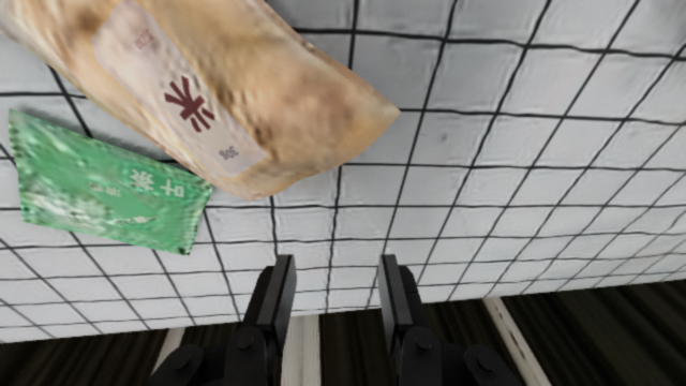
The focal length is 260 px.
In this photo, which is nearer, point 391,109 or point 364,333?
point 391,109

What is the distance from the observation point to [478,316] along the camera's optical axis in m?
0.627

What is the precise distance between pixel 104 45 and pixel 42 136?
3.35 inches

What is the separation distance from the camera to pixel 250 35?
92mm

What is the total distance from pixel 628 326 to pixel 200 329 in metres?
0.988

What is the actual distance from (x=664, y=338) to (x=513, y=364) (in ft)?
0.911

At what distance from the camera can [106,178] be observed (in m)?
0.155

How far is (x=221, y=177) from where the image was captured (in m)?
0.138

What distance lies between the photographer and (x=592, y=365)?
1.716 feet

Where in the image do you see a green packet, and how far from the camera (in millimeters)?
[91,195], 161 millimeters

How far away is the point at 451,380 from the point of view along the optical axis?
8.3cm

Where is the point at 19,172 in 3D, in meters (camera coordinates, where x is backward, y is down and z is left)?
(-0.150, -0.012, 0.185)

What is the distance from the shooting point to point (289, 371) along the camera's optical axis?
16.12 inches

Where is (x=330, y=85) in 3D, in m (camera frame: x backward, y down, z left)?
(-0.099, -0.040, 0.005)

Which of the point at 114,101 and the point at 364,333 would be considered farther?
the point at 364,333

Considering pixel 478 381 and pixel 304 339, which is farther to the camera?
pixel 304 339

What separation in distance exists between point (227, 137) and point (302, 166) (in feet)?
0.117

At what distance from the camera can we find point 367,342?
18.86 inches
